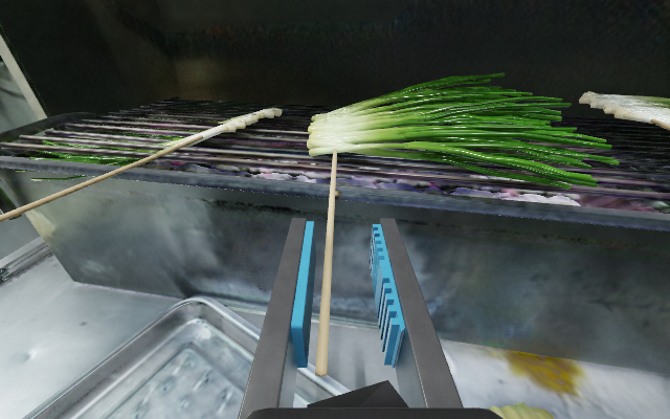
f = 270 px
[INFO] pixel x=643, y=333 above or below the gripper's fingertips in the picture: Below.
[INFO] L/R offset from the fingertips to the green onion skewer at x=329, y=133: 0.8 cm to the left.
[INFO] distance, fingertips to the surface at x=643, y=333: 30.9 cm.
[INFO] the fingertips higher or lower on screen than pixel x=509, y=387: Higher.
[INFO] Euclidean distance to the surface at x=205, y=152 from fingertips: 19.3 cm.
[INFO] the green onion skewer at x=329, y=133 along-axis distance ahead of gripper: 14.2 cm.
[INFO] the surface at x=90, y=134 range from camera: 29.1 cm.
